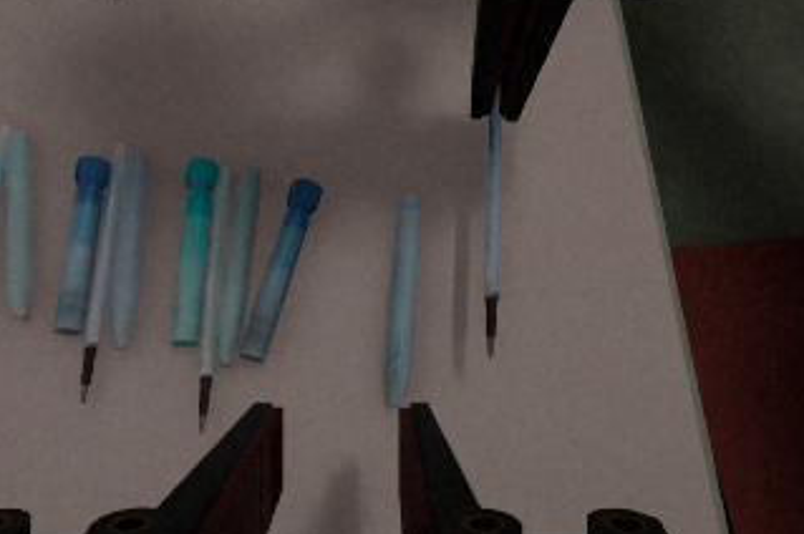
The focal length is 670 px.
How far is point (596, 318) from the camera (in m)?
0.261
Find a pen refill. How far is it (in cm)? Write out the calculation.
Position in the image: (205, 343)
Edges: (201, 432), (224, 166)
Size in pixels = sqrt((224 - 201)**2 + (432 - 166)**2) = 267 px
True size ~ 10.8 cm
Distance from the camera = focal length * true size / size in pixels = 670 * 10.8 / 267 = 27.1 cm
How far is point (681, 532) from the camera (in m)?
0.230
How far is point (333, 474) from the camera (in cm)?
23.8
